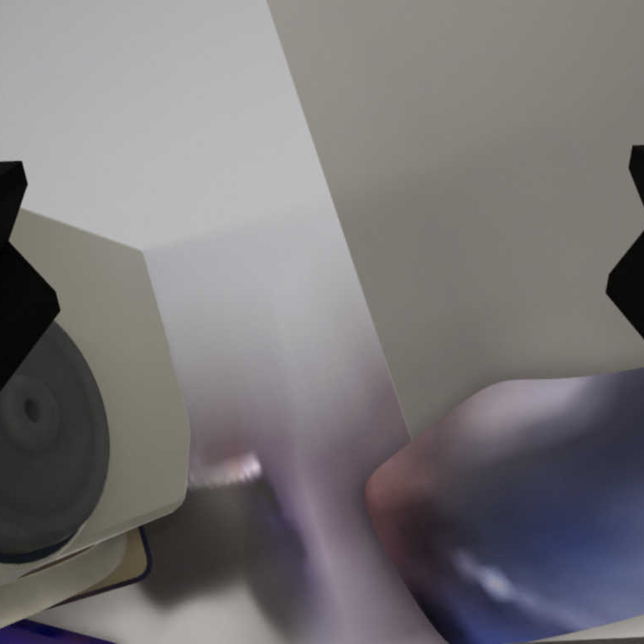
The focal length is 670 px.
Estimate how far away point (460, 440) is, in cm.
33.0
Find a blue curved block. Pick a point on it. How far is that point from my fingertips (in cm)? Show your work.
Where the fingertips would meet: at (333, 196), depth ~ 10.5 cm
Blue curved block: at (584, 511), depth ~ 30.8 cm
Ahead = object depth - fingertip depth = 30.8 - 10.5 = 20.3 cm
Right of the fingertips ~ 10.9 cm
Down from the fingertips ~ 10.7 cm
Straight-line distance = sqrt(ahead**2 + right**2 + down**2) = sqrt(20.3**2 + 10.9**2 + 10.7**2) = 25.4 cm
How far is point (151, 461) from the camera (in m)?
0.322
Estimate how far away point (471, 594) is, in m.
0.326
